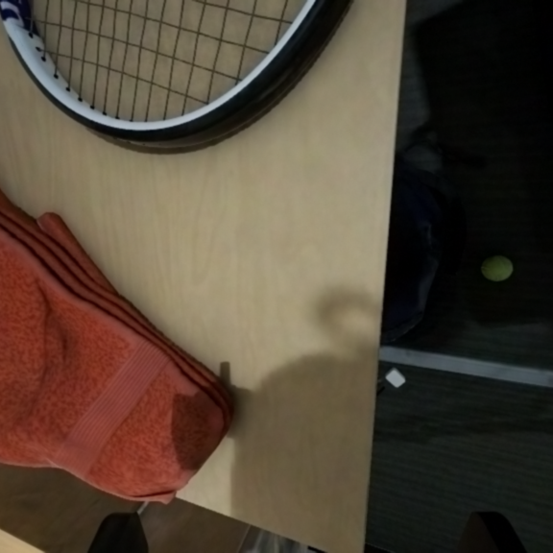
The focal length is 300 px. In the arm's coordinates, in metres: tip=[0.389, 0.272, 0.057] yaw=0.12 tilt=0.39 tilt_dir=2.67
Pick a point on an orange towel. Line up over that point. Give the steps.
Orange towel: at (12, 324)
Going straight down, the gripper lands at: (346, 349)
Gap right in the image ~ -0.236 m
Gap up in the image ~ 0.004 m
Image right, in the arm's axes = (cos(yaw), sin(yaw)) = (cos(0.12), sin(0.12)) = (0.993, 0.120)
Image up, in the arm's axes = (-sin(yaw), cos(yaw)) = (-0.120, 0.993)
Move = gap right * image right + gap up * image up = -0.236 * (0.993, 0.120) + 0.004 * (-0.120, 0.993) = (-0.235, -0.024) m
Goal = tip + move = (0.389, 0.272) + (-0.235, -0.024) = (0.154, 0.248) m
Length of the move = sqrt((-0.235)**2 + (-0.024)**2) = 0.236 m
Lined up before the move (within 0.02 m)? 0.236 >= 0.02, so no
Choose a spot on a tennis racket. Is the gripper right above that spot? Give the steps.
Tennis racket: at (292, 56)
Going straight down, the gripper lands at: (346, 349)
Gap right in the image ~ -0.030 m
Gap up in the image ~ 0.162 m
Image right, in the arm's axes = (cos(yaw), sin(yaw)) = (cos(0.12), sin(0.12)) = (0.993, 0.120)
Image up, in the arm's axes = (-sin(yaw), cos(yaw)) = (-0.120, 0.993)
Move = gap right * image right + gap up * image up = -0.030 * (0.993, 0.120) + 0.162 * (-0.120, 0.993) = (-0.049, 0.157) m
Goal = tip + move = (0.389, 0.272) + (-0.049, 0.157) = (0.340, 0.429) m
Length of the move = sqrt((-0.049)**2 + 0.157**2) = 0.164 m
Lined up (within 0.02 m)? 0.164 >= 0.02, so no
